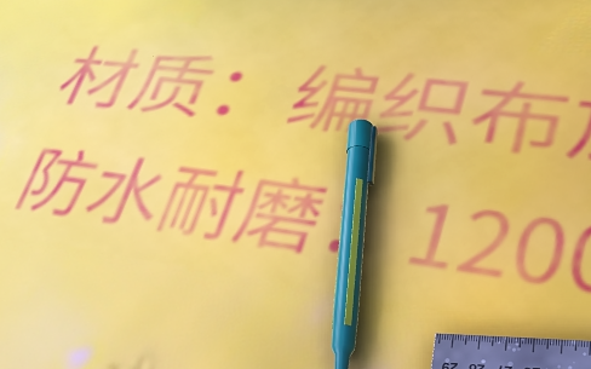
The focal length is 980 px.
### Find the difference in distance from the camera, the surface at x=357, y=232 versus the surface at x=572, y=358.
Around 2.3 inches.

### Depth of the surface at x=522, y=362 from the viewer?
Around 13.7 inches.

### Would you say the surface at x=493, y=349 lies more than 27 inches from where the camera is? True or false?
False.

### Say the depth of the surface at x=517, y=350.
Around 13.8 inches.

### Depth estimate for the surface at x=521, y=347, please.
Around 13.8 inches.

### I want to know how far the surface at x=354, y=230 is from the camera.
Around 15.8 inches.

